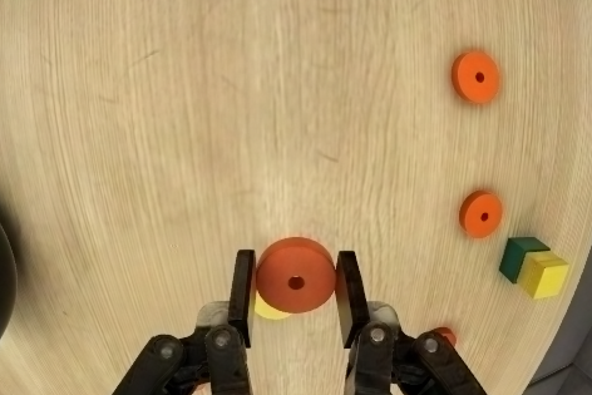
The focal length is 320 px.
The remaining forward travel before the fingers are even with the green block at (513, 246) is 54 mm.
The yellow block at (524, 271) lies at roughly 202 mm from the camera.
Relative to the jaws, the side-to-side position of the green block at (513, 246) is 184 mm to the right.
